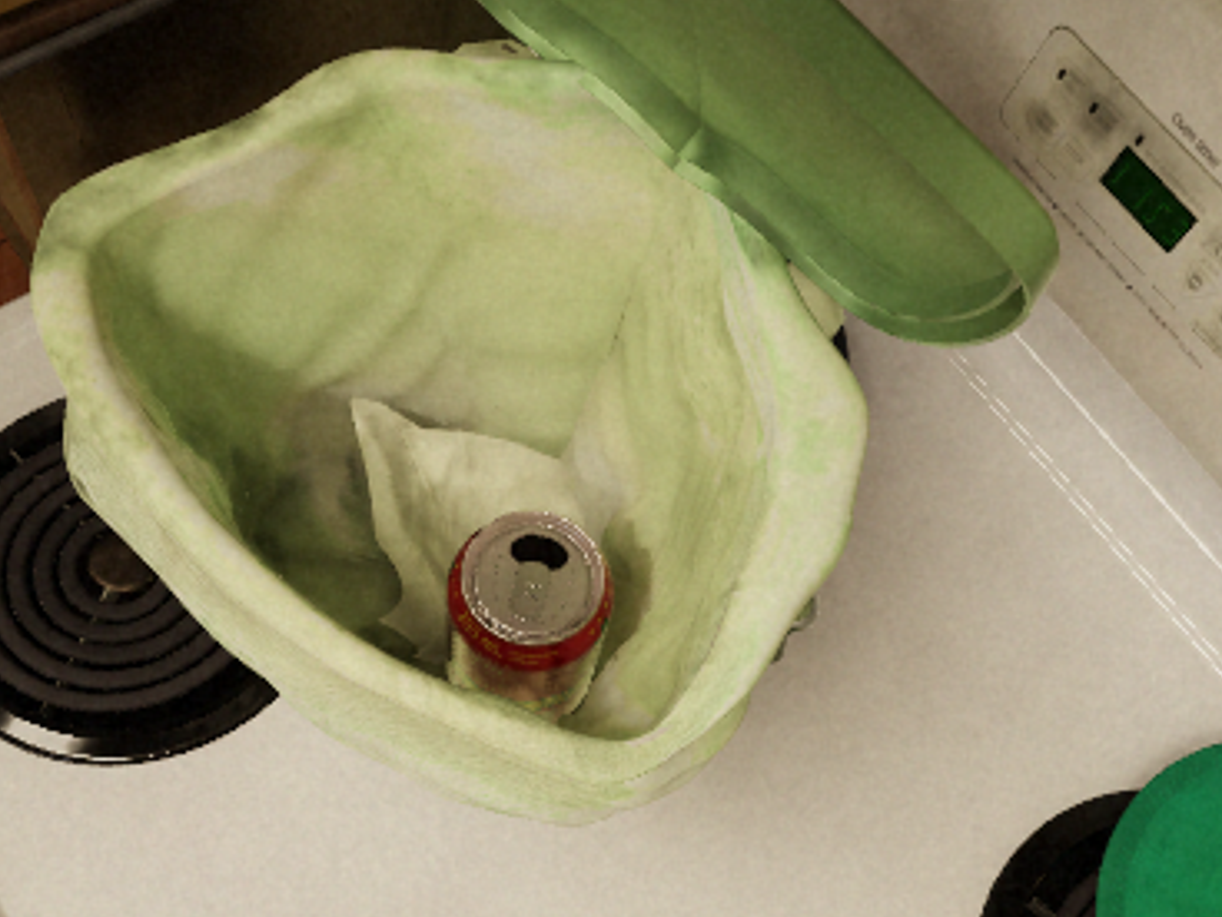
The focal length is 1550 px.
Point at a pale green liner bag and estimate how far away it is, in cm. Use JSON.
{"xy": [652, 343], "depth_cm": 61.9}
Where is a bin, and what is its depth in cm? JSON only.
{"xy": [954, 274], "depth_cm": 47.2}
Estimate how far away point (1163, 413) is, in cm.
66.7
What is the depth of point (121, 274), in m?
0.561
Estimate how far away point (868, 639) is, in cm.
74.8
